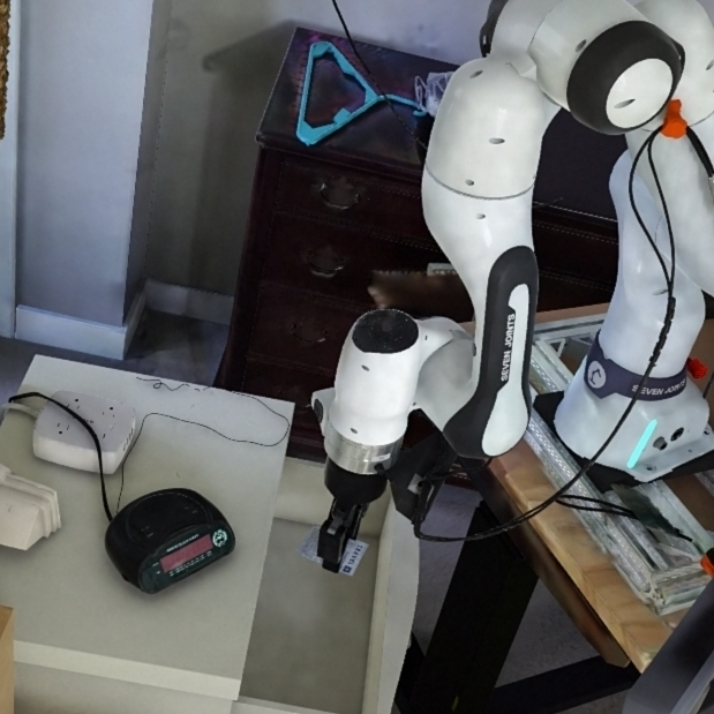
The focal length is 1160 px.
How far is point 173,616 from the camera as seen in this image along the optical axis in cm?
127.9

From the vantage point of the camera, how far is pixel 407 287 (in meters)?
2.134

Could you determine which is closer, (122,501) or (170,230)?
(122,501)

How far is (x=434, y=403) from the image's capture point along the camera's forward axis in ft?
4.131

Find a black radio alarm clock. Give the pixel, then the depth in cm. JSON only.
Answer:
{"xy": [190, 524], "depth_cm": 131.8}

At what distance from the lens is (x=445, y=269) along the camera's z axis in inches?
82.62

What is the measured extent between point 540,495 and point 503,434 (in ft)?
0.989

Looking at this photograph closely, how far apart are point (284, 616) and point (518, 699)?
0.595 m

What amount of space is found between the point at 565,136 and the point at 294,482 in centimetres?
93.5

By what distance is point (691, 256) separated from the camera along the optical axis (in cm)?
126.8

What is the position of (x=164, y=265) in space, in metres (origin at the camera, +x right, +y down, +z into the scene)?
(-0.453, -0.214, 2.740)

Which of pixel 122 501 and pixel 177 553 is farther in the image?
pixel 122 501

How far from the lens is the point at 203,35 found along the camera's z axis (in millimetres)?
2369

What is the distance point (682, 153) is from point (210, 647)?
0.717 meters

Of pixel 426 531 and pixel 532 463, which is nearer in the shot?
pixel 532 463

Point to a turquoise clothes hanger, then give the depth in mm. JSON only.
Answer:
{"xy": [344, 117], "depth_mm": 2049}

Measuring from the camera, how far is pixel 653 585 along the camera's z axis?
53.92 inches

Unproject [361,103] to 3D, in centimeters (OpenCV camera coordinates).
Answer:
(0.8, -46.0, 211.4)

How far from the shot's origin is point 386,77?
2.209m
